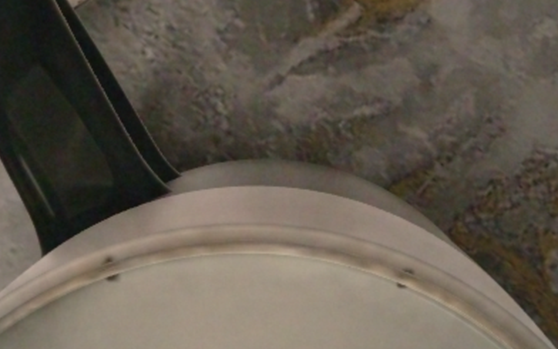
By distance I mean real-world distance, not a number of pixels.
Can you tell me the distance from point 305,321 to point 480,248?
106 millimetres

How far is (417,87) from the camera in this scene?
0.593ft

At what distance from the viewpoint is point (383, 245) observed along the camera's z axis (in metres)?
0.078

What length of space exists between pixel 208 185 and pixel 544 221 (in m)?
0.086

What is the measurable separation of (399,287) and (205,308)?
1.5 centimetres

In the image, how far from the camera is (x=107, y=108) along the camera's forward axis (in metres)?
0.116

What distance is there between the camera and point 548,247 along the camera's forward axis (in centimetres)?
17.9

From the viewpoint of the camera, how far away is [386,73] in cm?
18.1

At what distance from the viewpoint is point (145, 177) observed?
11.5 centimetres

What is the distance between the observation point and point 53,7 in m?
0.121

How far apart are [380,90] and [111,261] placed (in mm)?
110

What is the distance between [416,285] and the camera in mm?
77

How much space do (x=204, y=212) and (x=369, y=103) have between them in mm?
99

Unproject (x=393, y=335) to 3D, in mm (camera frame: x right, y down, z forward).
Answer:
(9, 13, 78)

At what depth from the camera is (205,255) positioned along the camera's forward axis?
78 millimetres

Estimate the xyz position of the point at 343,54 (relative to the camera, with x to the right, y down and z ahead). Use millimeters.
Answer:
(12, -22, 181)

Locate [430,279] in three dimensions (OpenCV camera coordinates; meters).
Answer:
(0.012, 0.008, 0.078)

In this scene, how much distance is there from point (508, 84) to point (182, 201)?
9.8cm
